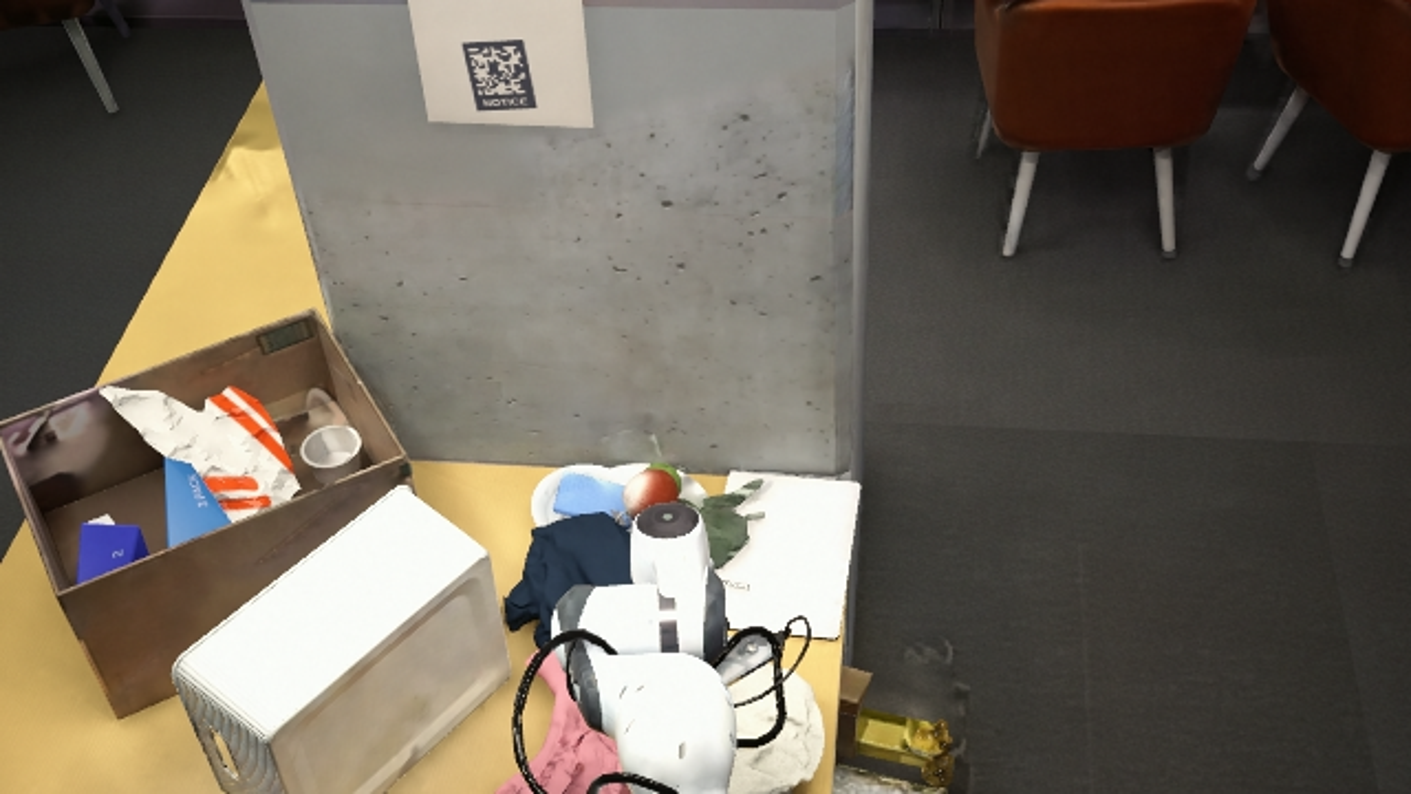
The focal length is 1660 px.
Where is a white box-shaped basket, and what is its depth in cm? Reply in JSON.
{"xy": [404, 673], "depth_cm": 207.9}
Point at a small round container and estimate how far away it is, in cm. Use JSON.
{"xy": [325, 451], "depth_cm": 247.9}
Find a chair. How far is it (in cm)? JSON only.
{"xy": [1032, 40], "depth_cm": 349.2}
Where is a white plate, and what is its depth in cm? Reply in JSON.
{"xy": [545, 486], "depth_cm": 247.8}
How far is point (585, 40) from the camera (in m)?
2.033
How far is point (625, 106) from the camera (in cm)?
209.8
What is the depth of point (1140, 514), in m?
3.411
